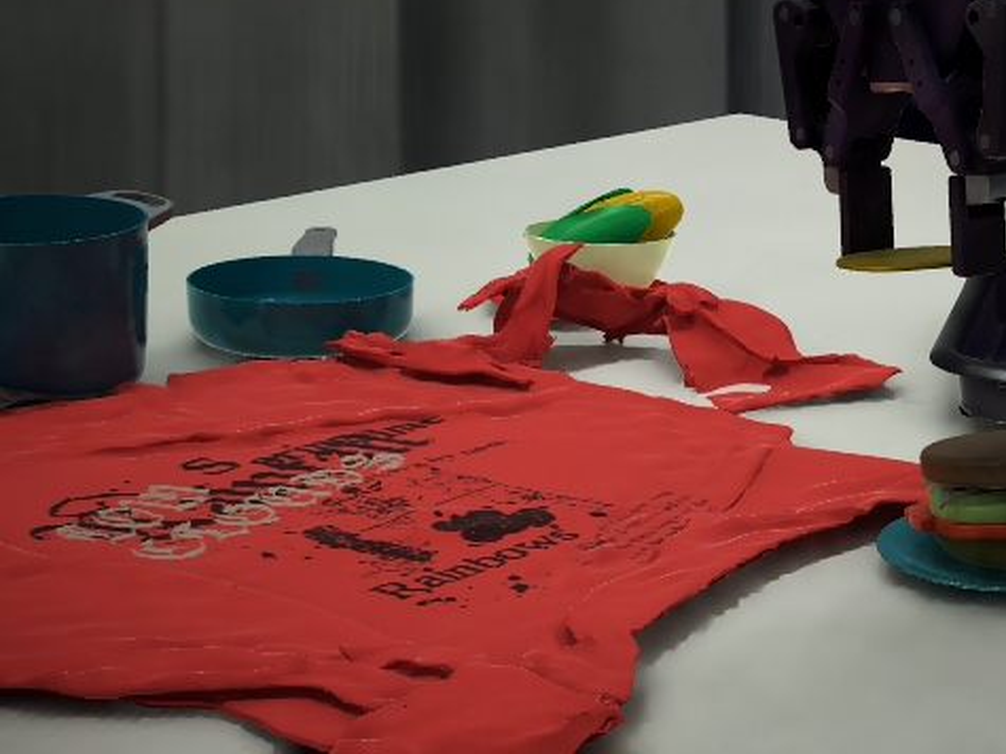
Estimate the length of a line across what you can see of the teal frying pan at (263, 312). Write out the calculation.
True size ≈ 11.2 cm
Edge pixels: (186, 292), (414, 292)
Size in the image = 414 - 186 = 228 px
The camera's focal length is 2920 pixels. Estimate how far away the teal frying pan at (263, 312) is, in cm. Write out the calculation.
Distance = focal length × true size / size in the image = 2920 × 11.2 / 228 = 143.4 cm
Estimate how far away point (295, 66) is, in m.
1.953
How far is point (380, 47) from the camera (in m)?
2.007
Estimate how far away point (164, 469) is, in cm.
123.0
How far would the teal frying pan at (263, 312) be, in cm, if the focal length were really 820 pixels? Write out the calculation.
Distance = focal length × true size / size in the image = 820 × 11.2 / 228 = 40.3 cm
